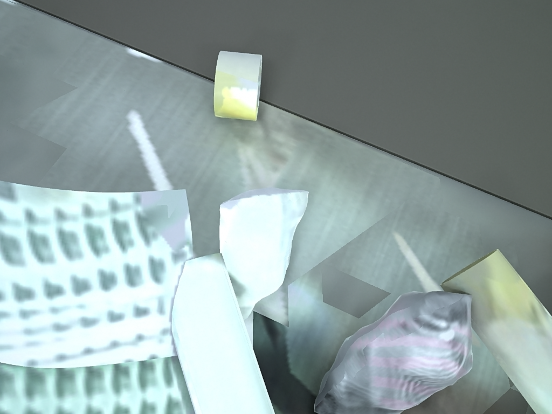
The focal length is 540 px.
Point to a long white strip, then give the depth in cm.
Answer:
[230, 371], 42.3 cm

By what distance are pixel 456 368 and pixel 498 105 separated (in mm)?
350

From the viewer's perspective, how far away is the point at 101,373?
1.374ft

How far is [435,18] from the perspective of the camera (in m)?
0.709

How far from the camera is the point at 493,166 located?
61.2 centimetres

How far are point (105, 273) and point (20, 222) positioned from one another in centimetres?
7.0

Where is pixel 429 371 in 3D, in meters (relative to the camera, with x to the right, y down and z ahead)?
(0.123, 0.131, 0.431)

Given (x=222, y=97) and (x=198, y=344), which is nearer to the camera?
(x=198, y=344)

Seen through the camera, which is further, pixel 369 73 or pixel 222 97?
pixel 369 73

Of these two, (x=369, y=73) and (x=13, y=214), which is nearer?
(x=13, y=214)

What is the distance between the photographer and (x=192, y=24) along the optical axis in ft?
2.244

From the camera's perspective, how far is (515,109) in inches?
25.57

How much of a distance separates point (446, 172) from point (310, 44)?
0.234 meters

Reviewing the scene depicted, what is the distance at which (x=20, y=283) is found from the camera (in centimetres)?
38.5

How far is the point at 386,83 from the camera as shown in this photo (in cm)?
65.7

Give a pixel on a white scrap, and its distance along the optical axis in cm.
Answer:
(262,213), 46.3 cm

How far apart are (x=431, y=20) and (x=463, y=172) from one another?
9.02 inches

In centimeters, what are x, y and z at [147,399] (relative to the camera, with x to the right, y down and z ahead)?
(-10.1, 15.2, 42.7)

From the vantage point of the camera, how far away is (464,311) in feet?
1.441
